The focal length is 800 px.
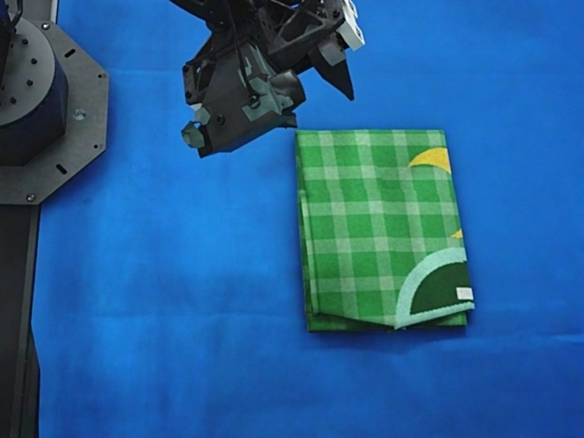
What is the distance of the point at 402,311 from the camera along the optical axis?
786 mm

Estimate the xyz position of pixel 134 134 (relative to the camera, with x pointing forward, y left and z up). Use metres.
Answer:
(0.836, 0.165, 0.089)

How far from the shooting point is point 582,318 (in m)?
0.840

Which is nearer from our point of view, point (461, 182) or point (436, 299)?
point (436, 299)

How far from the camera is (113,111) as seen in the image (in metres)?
0.839

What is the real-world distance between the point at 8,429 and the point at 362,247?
37.2 centimetres

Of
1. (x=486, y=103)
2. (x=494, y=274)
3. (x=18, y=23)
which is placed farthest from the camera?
(x=486, y=103)

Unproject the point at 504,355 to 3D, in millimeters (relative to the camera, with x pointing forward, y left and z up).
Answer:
(812, -216, -139)

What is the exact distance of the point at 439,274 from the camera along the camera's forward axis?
0.812 meters

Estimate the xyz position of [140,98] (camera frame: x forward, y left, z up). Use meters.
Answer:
(0.852, 0.162, 0.128)

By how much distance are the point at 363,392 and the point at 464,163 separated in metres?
0.282

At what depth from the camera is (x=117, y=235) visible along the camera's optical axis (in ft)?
2.604

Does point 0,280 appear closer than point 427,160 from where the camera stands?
Yes

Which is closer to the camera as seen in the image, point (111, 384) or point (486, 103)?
point (111, 384)

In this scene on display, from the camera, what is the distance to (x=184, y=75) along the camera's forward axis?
0.669 metres

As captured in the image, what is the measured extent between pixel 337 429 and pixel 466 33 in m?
0.488

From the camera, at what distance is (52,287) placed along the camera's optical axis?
750 millimetres

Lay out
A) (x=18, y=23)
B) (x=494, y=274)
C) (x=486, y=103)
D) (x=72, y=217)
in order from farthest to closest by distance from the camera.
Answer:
1. (x=486, y=103)
2. (x=494, y=274)
3. (x=72, y=217)
4. (x=18, y=23)

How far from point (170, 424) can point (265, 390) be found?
9.4 centimetres

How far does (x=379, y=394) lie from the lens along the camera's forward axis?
77.9 cm

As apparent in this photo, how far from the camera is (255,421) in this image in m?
0.752

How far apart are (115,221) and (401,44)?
0.388m

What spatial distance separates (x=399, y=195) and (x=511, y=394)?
0.229 metres
